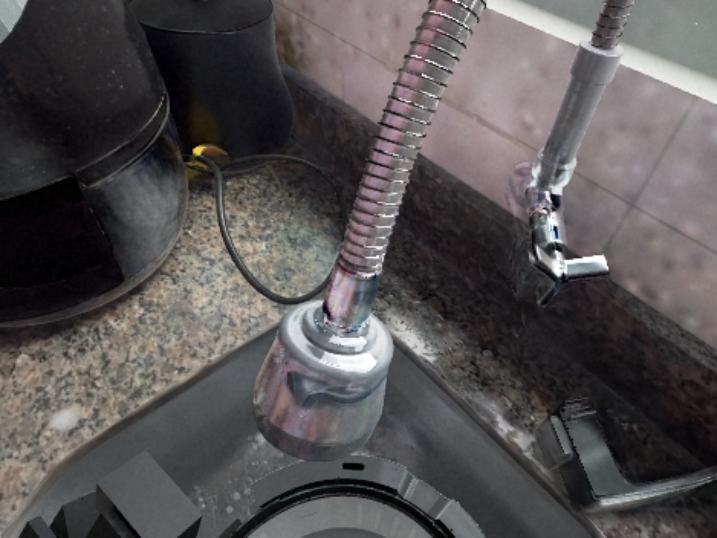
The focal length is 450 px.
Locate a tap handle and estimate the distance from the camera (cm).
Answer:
(587, 271), 26.8 cm

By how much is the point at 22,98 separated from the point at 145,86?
9.5 centimetres

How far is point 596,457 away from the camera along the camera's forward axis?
30.7cm

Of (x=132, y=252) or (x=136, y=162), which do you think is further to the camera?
(x=132, y=252)

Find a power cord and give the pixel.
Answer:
(204,153)

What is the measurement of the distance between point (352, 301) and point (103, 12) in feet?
0.99

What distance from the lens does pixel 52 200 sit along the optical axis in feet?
1.67

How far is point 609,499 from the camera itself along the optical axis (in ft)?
0.97

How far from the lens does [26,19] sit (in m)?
0.28

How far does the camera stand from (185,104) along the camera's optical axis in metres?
0.50

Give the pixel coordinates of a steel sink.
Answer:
[175,390]

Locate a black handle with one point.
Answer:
(589, 460)

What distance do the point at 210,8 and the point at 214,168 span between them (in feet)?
0.54

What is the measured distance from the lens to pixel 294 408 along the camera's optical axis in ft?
0.53

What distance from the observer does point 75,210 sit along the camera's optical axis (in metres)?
0.50

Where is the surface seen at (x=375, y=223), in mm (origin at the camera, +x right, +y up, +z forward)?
(6, 14, 143)

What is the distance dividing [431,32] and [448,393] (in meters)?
0.33

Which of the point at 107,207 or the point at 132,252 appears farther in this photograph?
the point at 132,252

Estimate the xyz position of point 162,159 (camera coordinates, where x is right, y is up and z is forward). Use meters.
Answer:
(-0.167, 0.095, 0.410)

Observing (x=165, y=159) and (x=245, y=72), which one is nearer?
(x=165, y=159)

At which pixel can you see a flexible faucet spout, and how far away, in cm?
(294,382), 16.0 cm

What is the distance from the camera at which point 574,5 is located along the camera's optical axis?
0.31m
